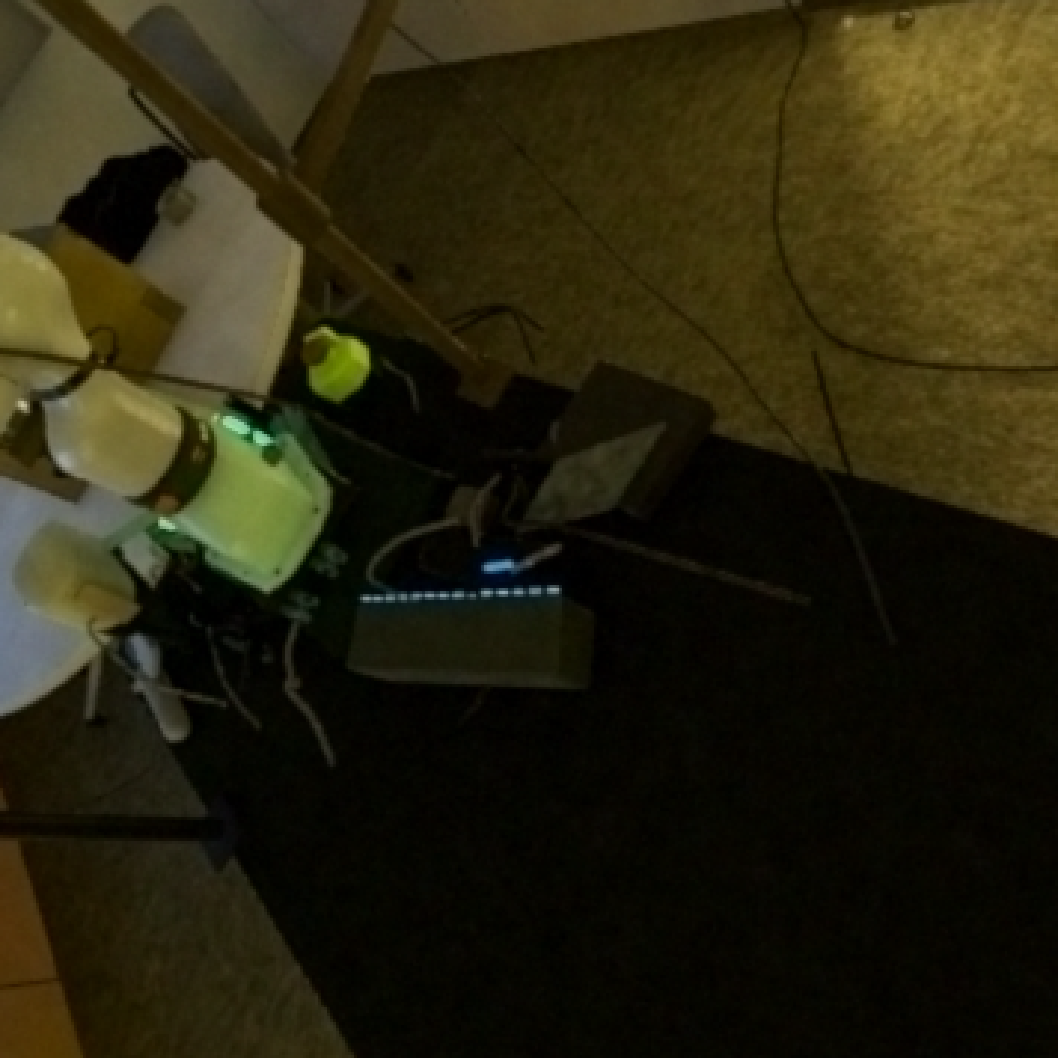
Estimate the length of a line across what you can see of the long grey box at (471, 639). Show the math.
True size ≈ 7.3 cm
Endpoints: (469, 683), (473, 597)
Apparent size = √((473 - 469)² + (683 - 597)²) = 86 px
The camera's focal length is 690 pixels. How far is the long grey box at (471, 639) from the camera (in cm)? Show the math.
Distance = focal length × true size / apparent size = 690 × 7.3 / 86 = 58.6 cm
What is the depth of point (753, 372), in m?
1.43
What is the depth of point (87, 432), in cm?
67.3
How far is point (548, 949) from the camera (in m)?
0.51
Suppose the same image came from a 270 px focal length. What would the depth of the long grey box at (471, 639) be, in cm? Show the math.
Distance = focal length × true size / apparent size = 270 × 7.3 / 86 = 22.9 cm
